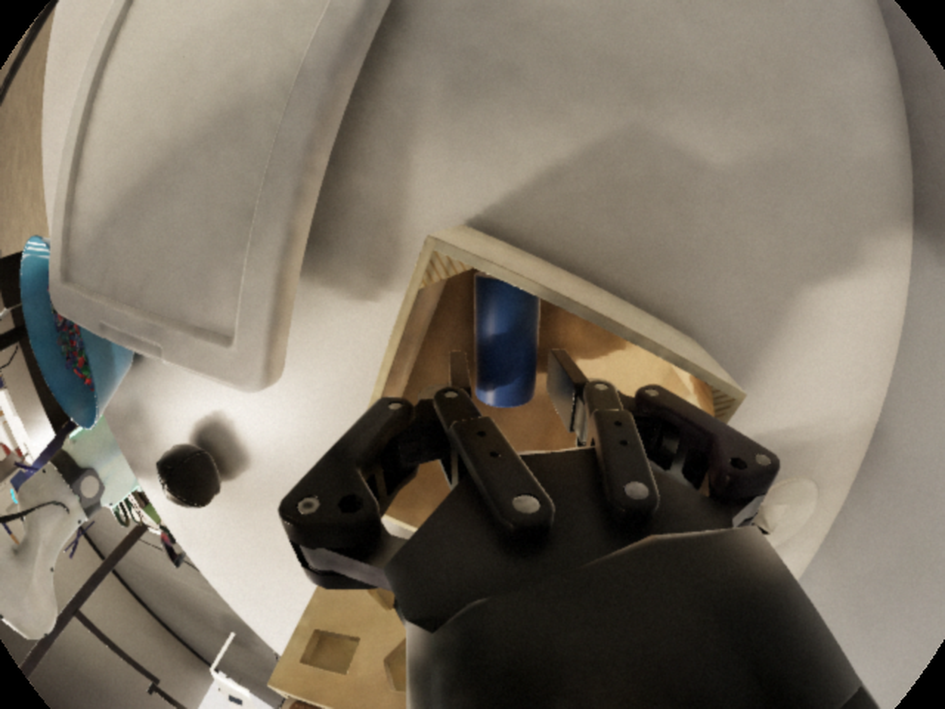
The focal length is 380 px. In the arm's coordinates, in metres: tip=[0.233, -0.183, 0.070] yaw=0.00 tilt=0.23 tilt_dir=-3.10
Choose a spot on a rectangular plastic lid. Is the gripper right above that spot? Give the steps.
Rectangular plastic lid: pixel (234, 152)
Spot straight below the gripper: (508, 357)
Gap right in the picture ≈ -0.123 m
Gap up in the picture ≈ 0.108 m
Picture right, in the arm's axes = (cos(yaw), sin(yaw)) = (cos(0.00), sin(0.00)) = (1.000, 0.000)
Picture up, in the arm's axes = (-sin(yaw), cos(yaw)) = (0.000, 1.000)
Move = gap right × picture right + gap up × picture up = -0.123 × (1.000, 0.000) + 0.108 × (0.000, 1.000) = (-0.123, 0.108) m
Target = tip + move = (0.233, -0.183) + (-0.123, 0.108) = (0.110, -0.075) m
Distance to move = √((-0.123)² + 0.108²) = 0.164 m
Lined up (within 0.02 m)? 0.164 ≥ 0.02, so no
